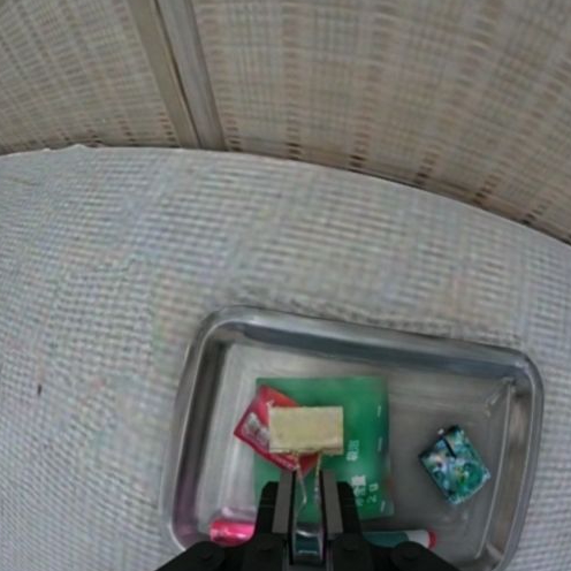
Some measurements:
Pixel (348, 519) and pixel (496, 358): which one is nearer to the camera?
Pixel (348, 519)
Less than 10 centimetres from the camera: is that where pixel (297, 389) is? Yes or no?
No
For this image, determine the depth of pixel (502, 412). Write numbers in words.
Eighteen centimetres
